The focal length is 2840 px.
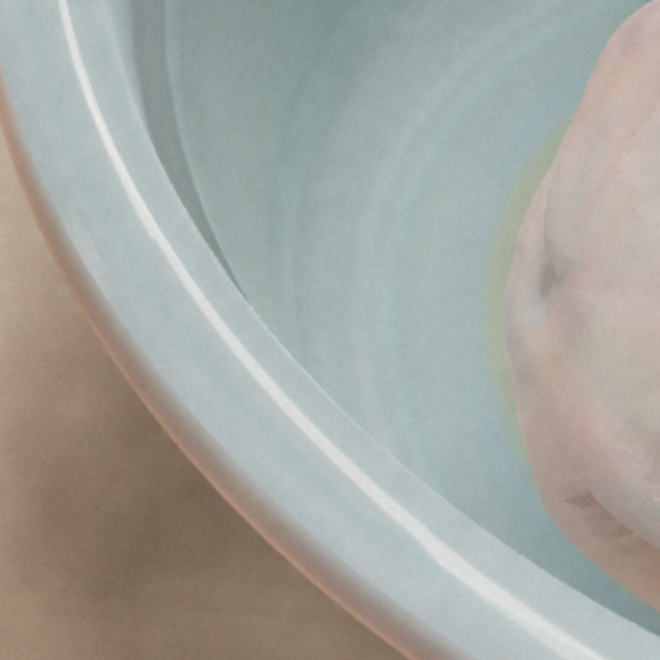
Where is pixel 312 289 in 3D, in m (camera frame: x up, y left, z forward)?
(0.005, 0.002, 0.345)

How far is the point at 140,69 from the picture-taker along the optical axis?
0.957 feet

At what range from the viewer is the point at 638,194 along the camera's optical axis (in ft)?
0.800

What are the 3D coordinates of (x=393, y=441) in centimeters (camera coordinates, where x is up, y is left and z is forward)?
(-1.3, -0.8, 33.7)

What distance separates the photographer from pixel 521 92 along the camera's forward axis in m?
0.375

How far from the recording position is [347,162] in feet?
1.181

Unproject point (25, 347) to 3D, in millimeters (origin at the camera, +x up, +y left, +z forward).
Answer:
(-2, 37, 343)

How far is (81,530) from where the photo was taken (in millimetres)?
328

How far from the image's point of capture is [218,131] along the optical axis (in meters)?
0.317

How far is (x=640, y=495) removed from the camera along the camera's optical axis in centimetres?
24.6

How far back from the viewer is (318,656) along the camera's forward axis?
321 mm

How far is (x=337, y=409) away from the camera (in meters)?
0.245
